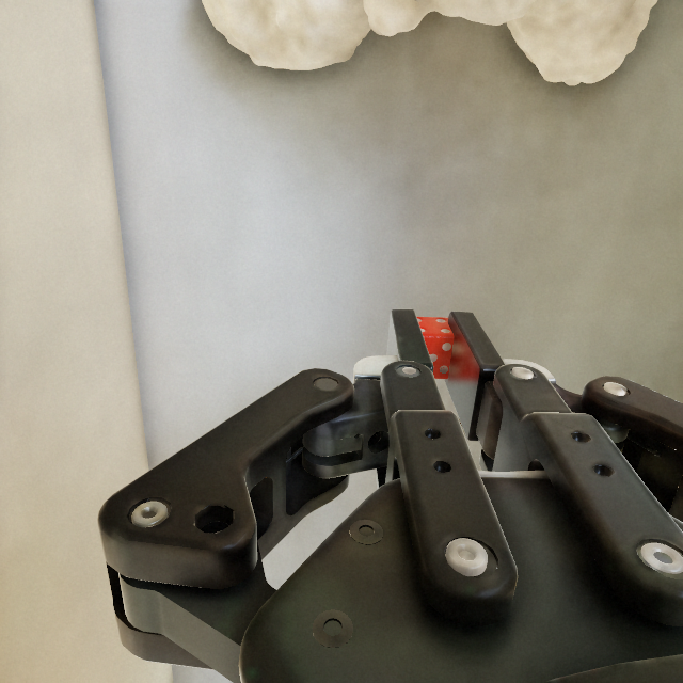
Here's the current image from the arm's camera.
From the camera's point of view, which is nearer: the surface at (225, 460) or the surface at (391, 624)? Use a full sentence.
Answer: Of the surface at (225, 460) and the surface at (391, 624), the lower depth value goes to the surface at (391, 624).
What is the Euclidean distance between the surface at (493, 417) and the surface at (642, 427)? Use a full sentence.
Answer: The distance of the surface at (493, 417) from the surface at (642, 427) is about 3.0 cm.
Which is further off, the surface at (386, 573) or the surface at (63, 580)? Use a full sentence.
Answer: Comparing how far the surface at (386, 573) and the surface at (63, 580) are from the camera, the farther is the surface at (63, 580).
